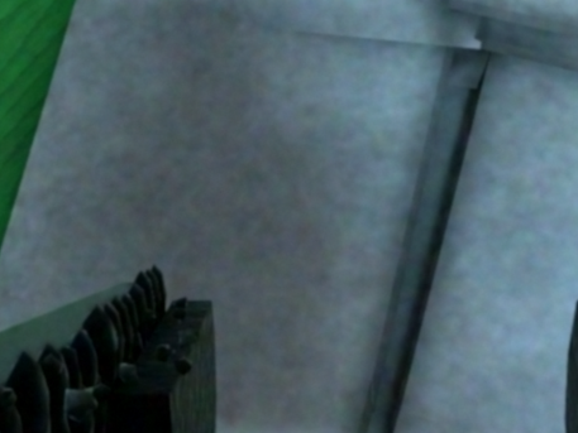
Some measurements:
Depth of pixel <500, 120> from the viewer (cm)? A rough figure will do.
19
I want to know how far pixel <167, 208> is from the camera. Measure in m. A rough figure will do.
0.20
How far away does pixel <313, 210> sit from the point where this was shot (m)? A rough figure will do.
0.19
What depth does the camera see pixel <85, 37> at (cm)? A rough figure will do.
21
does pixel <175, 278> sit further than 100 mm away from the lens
yep
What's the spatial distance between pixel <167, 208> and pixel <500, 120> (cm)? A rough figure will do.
6
